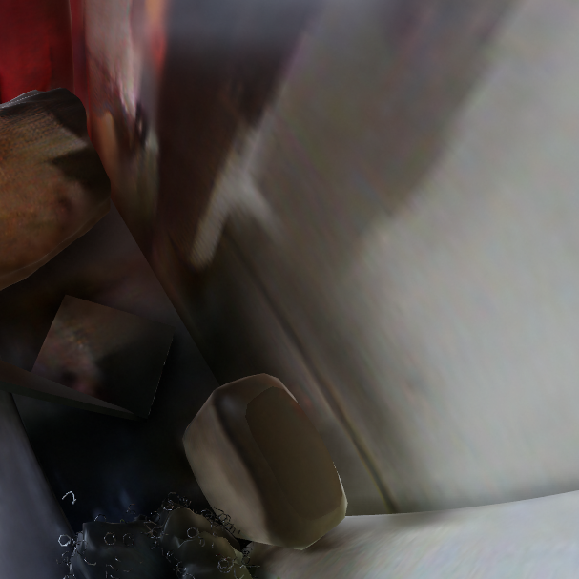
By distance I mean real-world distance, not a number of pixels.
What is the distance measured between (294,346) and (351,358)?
0.020 m

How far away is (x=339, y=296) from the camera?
7.8 cm

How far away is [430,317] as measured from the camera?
0.061 metres

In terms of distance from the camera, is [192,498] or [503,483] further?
[192,498]

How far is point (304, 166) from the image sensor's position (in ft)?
0.239

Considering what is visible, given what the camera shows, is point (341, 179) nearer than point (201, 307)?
Yes

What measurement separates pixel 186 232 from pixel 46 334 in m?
0.061

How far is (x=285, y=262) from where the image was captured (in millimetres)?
88

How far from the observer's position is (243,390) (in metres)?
0.076

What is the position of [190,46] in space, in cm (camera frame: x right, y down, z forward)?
(-2.1, -6.3, 8.5)

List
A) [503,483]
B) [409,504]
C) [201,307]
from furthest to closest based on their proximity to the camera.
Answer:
[201,307] > [409,504] > [503,483]

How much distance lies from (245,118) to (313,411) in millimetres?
73

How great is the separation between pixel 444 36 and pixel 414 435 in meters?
0.067

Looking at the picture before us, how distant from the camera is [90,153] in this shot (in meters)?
0.112

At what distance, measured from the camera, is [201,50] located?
0.270ft

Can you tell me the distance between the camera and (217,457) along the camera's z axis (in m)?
0.081

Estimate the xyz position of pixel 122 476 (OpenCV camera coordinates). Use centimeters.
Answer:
(-5.1, 5.8, 10.3)
